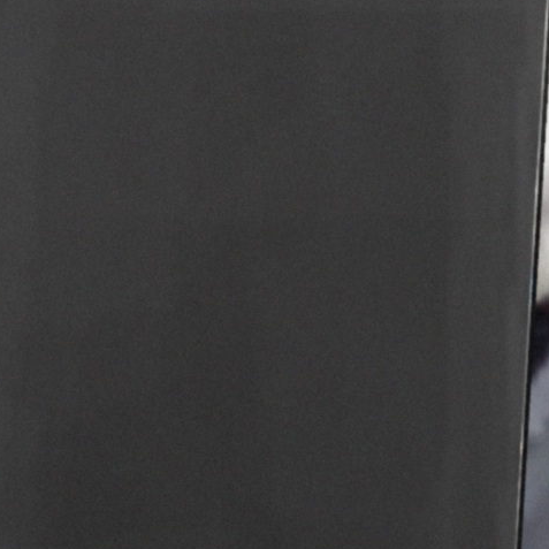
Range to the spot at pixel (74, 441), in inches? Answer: 1.8 inches.
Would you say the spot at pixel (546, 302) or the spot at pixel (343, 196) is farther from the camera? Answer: Looks like the spot at pixel (546, 302).
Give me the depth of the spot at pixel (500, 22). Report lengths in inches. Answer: 1.8 inches or so.
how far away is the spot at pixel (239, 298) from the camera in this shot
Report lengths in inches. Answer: I'd estimate 1.8 inches.
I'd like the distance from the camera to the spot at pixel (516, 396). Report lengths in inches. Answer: The camera is 1.9 inches from the spot at pixel (516, 396).
